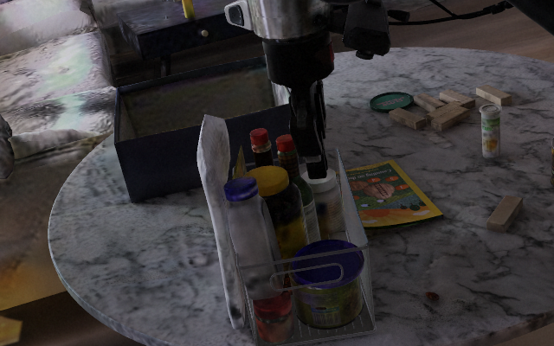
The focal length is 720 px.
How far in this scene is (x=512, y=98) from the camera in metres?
1.347

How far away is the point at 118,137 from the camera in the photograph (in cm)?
122.1

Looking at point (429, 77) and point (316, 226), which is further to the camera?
point (429, 77)

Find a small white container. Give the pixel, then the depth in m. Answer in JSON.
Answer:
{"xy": [487, 140], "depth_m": 1.143}

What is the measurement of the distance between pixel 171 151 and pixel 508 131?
1.889 feet

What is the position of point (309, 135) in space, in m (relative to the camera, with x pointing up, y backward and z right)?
(0.040, -0.758, 0.034)

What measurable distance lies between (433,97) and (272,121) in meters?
0.385

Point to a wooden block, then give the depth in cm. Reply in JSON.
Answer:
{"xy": [407, 115], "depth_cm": 131.8}

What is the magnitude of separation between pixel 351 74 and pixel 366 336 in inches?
33.29

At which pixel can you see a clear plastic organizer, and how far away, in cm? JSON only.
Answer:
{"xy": [313, 306], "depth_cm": 81.9}

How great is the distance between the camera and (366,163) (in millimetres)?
1215

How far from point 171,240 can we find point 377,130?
0.451m

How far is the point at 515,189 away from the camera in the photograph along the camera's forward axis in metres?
1.071

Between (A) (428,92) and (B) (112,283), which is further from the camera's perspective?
(A) (428,92)

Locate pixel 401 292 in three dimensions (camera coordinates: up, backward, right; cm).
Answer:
(-15.1, -90.2, 15.7)

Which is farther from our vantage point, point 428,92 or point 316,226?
point 428,92

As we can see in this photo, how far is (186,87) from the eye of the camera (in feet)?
4.664

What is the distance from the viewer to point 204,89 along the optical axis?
143.0 centimetres

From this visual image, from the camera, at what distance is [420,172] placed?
1.158 m

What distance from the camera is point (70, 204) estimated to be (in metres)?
1.251
